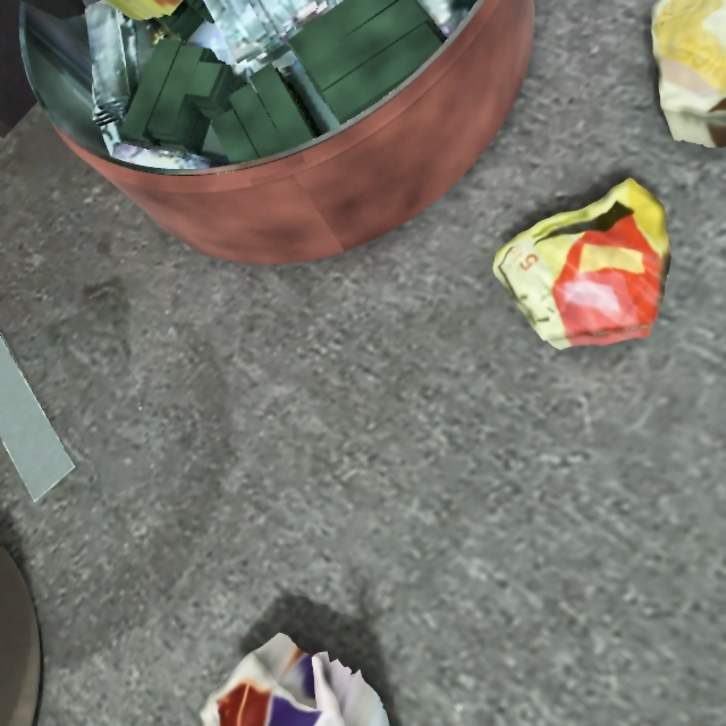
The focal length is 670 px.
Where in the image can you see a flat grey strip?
(51, 461)

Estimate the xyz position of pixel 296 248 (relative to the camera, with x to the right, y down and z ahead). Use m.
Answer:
(-0.030, -0.051, 0.298)

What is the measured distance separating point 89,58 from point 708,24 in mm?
287

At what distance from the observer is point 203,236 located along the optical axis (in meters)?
0.299

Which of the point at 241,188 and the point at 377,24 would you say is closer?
the point at 241,188

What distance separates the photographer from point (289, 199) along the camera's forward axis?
25.9 cm

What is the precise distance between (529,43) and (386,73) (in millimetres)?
78

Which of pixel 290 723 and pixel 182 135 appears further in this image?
pixel 182 135

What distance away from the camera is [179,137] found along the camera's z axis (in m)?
0.294

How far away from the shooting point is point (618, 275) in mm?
231

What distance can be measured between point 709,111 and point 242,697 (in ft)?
0.887

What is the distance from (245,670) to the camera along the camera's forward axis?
0.229 m

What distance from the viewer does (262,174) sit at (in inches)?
9.61

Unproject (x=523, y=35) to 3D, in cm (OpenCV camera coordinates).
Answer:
(6.8, -13.9, 28.2)

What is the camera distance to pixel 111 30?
0.329 metres

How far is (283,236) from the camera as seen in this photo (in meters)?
0.286

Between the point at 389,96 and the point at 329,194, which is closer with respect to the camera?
the point at 389,96

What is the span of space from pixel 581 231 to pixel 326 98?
0.115 meters
